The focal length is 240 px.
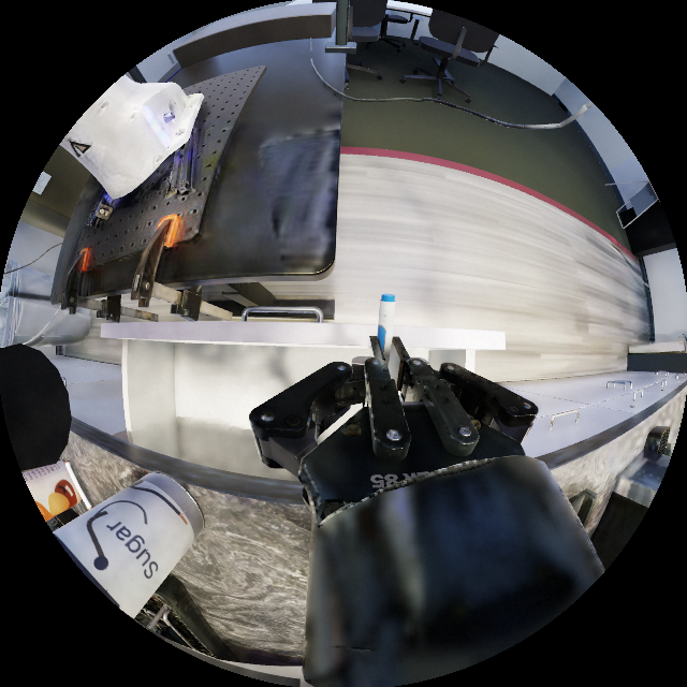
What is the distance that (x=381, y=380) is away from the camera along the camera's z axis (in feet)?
0.326

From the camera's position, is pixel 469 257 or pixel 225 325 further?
pixel 469 257

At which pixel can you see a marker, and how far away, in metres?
(385, 317), 0.150 metres

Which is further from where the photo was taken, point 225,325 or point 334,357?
point 334,357

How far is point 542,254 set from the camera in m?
1.039

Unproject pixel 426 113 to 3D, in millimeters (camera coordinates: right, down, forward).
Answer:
(605, -1674, 1084)

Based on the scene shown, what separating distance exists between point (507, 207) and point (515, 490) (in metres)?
1.642

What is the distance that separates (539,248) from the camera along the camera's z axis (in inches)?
40.98

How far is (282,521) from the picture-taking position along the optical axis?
0.155m

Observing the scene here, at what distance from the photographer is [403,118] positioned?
1.075 meters

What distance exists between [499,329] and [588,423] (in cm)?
83.1

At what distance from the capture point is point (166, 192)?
7.98 inches

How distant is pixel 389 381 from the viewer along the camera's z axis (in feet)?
0.324

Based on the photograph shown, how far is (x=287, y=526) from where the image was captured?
0.155m

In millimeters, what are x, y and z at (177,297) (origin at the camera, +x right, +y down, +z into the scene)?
(-210, -58, 249)

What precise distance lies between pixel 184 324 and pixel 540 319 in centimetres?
150.9

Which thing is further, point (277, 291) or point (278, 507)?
point (277, 291)

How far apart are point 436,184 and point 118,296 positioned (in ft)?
4.692
